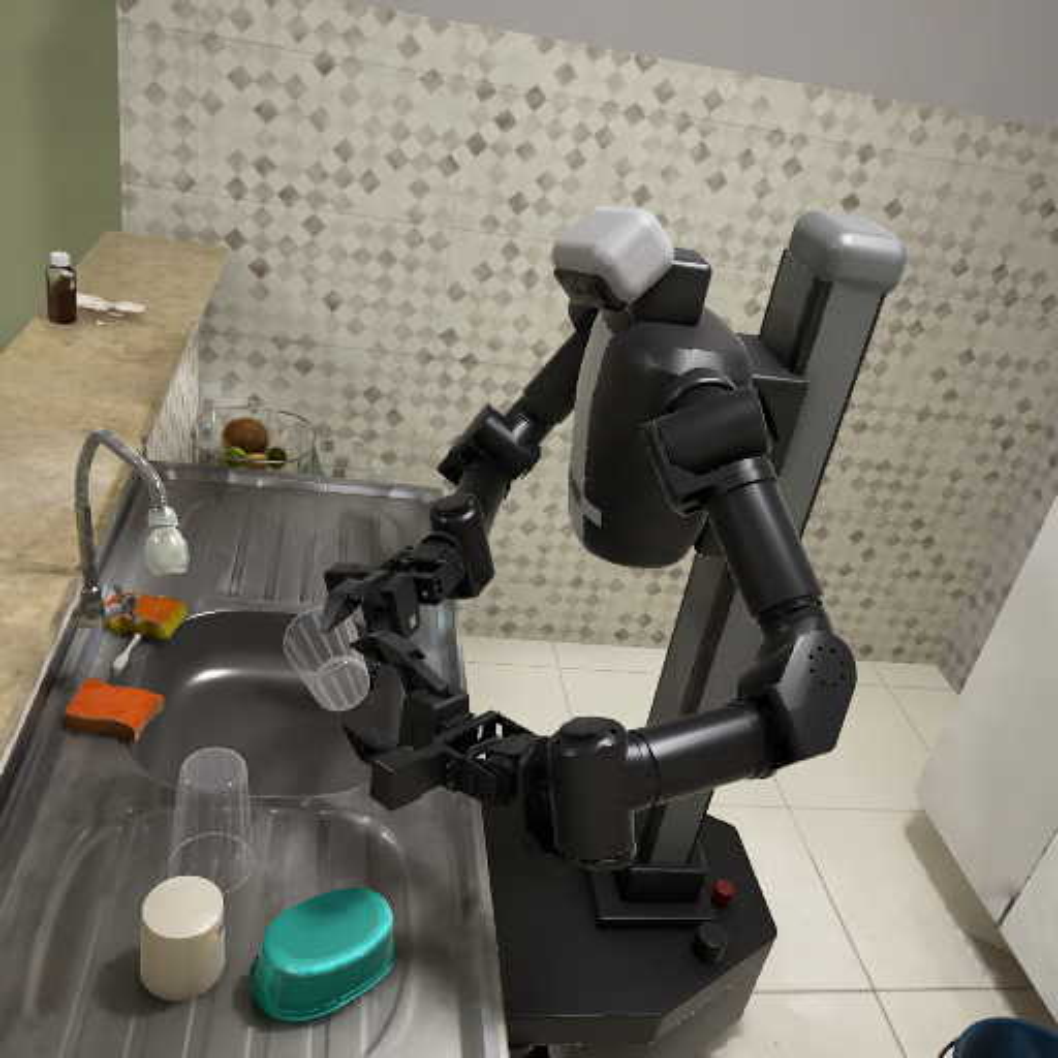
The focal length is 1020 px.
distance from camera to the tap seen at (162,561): 95.4 centimetres
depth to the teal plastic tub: 94.8 centimetres
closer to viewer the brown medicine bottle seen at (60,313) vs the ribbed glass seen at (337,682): the ribbed glass
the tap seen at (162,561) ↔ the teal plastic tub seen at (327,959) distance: 40.3 centimetres
